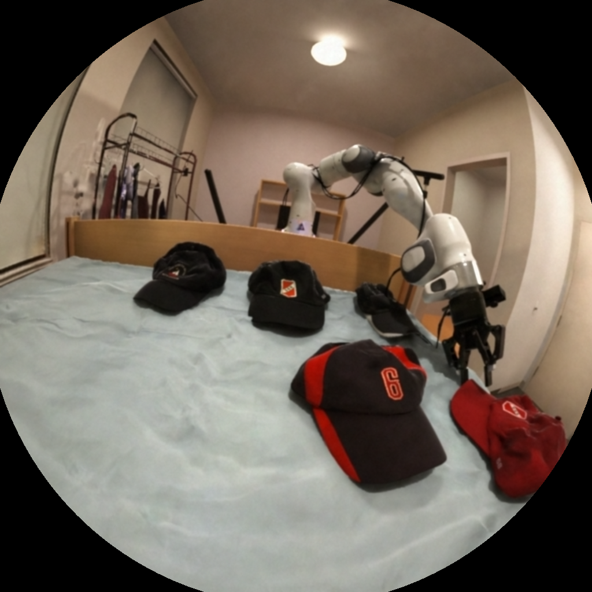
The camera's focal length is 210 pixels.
<question>Which is nearer to the camera, would you say: the clothes rack at pixel (x=122, y=191) or the black cap at pixel (x=204, y=271)?</question>
<answer>The black cap.</answer>
<question>Which is closer to where the photo was taken from, the red cap at pixel (x=480, y=421) or the surface at (x=498, y=280)?</question>
<answer>The red cap at pixel (x=480, y=421).</answer>
<question>Which is nearest the camera out of the surface at (x=509, y=345) and the surface at (x=69, y=220)?</question>
<answer>The surface at (x=69, y=220).</answer>
<question>Determine whether the surface at (x=371, y=251) is positioned farther from the camera than the surface at (x=303, y=428).</question>
<answer>Yes.</answer>
<question>Of the surface at (x=258, y=455) and the surface at (x=426, y=173), which is a longer way from the camera?</question>
<answer>The surface at (x=426, y=173).</answer>
<question>how far away is the red cap at pixel (x=480, y=421) from the black cap at pixel (x=204, y=271)
Answer in centimetres. A rough figure will do. Spell it out.</question>
<answer>Sixty-one centimetres.</answer>
